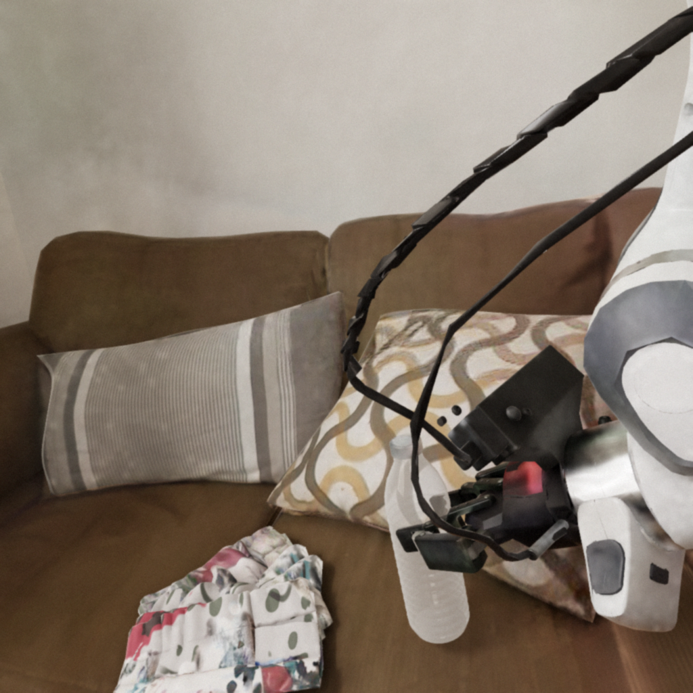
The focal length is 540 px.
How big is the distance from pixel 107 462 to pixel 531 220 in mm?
923

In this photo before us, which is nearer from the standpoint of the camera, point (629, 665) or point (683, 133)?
point (683, 133)

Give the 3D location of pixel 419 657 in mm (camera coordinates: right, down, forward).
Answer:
(71, 301, 521)

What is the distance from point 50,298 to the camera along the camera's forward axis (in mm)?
1210

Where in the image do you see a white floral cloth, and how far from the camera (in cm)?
(222,622), 55.6 cm

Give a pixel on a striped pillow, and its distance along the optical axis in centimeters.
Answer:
[214,375], 94.9 centimeters

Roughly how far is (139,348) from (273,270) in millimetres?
317

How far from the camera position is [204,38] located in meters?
1.426

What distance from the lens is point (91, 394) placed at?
3.345ft

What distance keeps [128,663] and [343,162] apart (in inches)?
48.69

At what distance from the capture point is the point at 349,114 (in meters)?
1.411

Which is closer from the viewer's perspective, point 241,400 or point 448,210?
point 448,210

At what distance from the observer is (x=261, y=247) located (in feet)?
3.830

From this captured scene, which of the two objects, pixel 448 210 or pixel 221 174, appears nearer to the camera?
pixel 448 210

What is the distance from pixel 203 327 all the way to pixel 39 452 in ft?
1.434

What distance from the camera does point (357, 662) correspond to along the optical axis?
526 millimetres

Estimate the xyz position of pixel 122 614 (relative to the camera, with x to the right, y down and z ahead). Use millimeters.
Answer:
(-266, 317, 637)

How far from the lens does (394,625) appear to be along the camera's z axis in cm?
55.8

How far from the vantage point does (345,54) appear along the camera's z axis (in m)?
1.373
